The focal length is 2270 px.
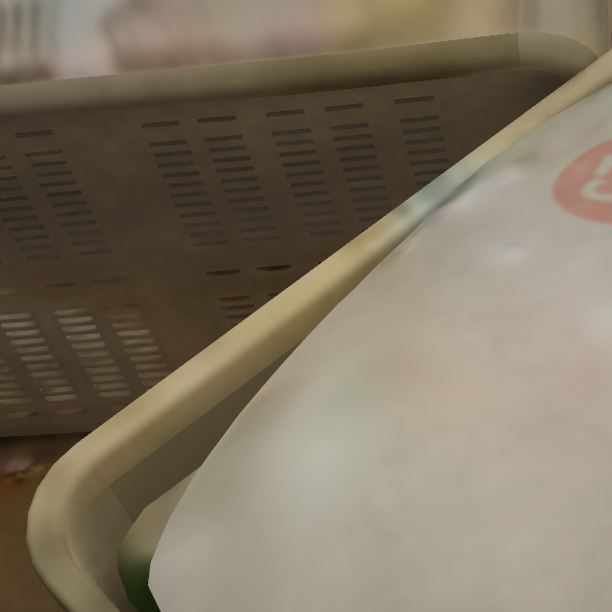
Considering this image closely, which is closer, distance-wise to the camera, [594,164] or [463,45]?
[594,164]

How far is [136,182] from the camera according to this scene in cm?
138.7

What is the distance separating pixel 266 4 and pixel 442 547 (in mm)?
413

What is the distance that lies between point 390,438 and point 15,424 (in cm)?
62.1

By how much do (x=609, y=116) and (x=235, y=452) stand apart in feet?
0.93

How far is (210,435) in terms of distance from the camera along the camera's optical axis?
1208mm

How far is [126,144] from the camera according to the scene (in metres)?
1.35

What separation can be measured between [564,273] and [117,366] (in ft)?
1.69

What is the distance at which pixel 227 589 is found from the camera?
1.06 m

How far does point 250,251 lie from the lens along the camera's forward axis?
1448 mm

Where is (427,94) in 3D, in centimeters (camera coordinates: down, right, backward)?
(-12.2, 7.0, -130.5)

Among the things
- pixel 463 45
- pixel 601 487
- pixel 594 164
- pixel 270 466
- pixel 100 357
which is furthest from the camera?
pixel 100 357

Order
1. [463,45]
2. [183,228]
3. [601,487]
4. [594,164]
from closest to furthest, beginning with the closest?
[601,487] → [594,164] → [463,45] → [183,228]

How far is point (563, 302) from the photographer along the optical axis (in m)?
1.12

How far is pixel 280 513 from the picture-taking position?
107.2 cm

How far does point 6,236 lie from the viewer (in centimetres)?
144.3

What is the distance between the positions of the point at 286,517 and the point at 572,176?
0.26m

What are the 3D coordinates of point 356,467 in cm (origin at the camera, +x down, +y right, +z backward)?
(7.7, 2.4, -107.9)

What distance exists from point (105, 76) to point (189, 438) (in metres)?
0.24

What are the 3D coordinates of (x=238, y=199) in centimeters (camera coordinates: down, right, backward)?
(-6.6, -4.2, -140.3)

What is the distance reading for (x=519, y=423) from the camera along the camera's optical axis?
1069 mm

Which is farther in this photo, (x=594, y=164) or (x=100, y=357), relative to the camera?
(x=100, y=357)
